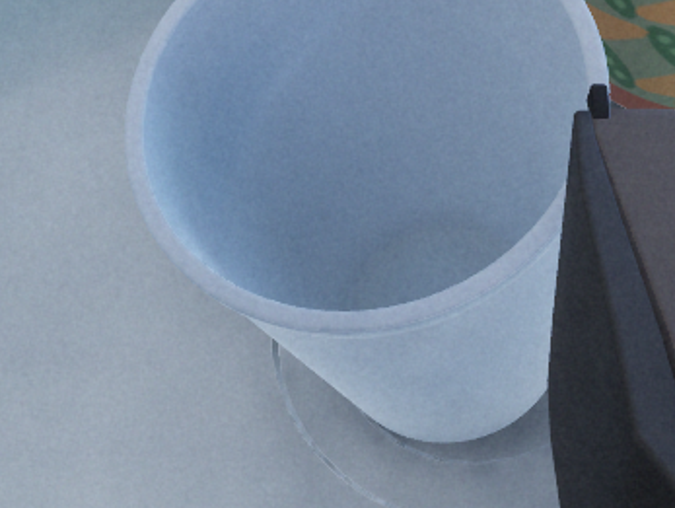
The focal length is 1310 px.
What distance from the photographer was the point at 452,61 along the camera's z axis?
6.08 inches

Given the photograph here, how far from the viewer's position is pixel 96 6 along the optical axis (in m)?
0.218

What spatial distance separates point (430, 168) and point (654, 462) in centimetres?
11.7

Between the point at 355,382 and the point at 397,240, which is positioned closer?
the point at 355,382

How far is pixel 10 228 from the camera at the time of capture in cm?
20.9

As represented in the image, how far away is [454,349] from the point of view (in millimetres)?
132

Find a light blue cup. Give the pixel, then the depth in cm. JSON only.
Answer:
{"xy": [376, 191], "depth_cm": 18.0}

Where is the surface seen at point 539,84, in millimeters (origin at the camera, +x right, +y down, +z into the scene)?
(23, -19, 144)

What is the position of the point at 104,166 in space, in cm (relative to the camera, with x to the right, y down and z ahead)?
(-3.7, -1.4, 21.0)

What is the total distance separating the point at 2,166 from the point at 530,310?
0.362ft

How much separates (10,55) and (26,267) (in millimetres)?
38

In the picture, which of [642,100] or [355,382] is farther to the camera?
[642,100]

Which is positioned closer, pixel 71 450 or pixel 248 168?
pixel 248 168

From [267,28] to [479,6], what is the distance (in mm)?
24

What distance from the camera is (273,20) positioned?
14.5 cm

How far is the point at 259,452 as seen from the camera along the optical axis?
18.6cm

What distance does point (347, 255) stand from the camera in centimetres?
18.5

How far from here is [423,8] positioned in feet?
0.482
